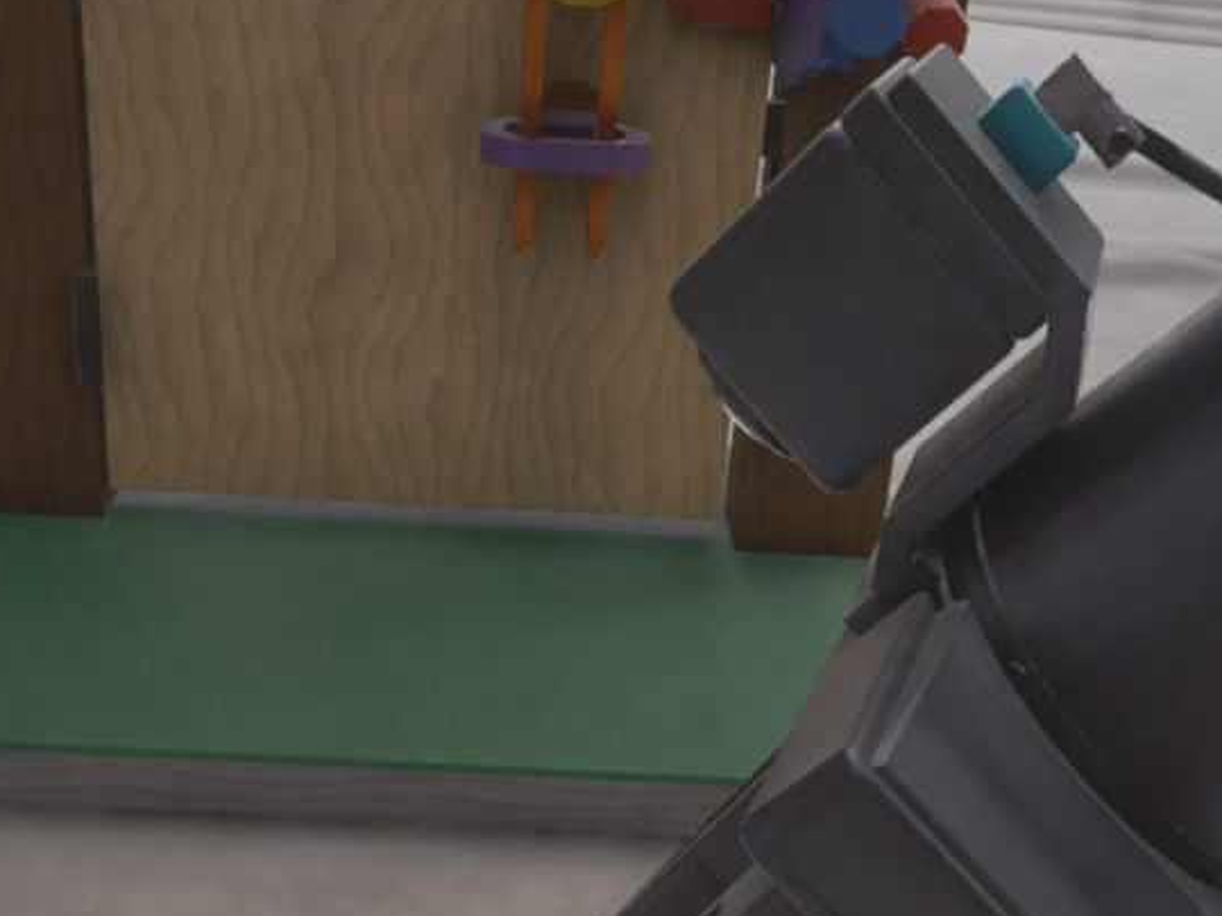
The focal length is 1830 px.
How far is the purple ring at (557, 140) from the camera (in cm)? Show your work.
Real span ~ 3.5 cm
Edge pixels: (480, 136), (648, 146)
Apparent span = sqrt((648 - 480)**2 + (146 - 136)**2) = 168 px
Depth = focal length * real span / apparent span = 1830 * 3.5 / 168 = 38.1 cm
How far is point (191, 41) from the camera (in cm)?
39.6
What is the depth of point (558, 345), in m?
0.429
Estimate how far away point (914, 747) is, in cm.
17.1
